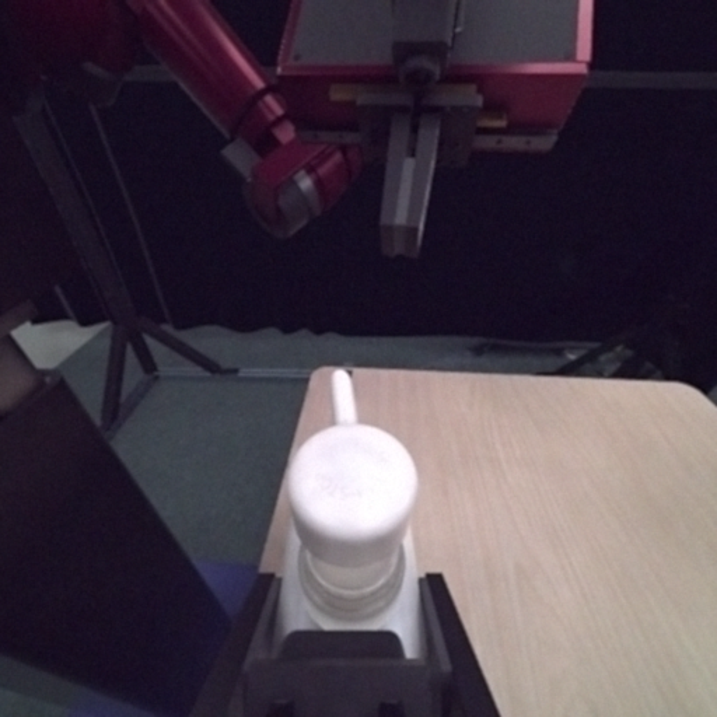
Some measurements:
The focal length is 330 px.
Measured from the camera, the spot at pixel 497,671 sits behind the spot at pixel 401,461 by 7 in.
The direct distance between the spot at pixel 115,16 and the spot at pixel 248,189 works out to 9 in.
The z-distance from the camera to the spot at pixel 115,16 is 15 in.
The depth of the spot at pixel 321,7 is 7 in.
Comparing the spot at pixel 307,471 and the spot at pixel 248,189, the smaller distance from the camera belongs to the spot at pixel 307,471.
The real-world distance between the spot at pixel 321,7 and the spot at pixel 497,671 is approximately 18 in.
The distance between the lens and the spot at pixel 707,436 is 17 in.
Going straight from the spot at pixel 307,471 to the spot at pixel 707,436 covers 24 in.
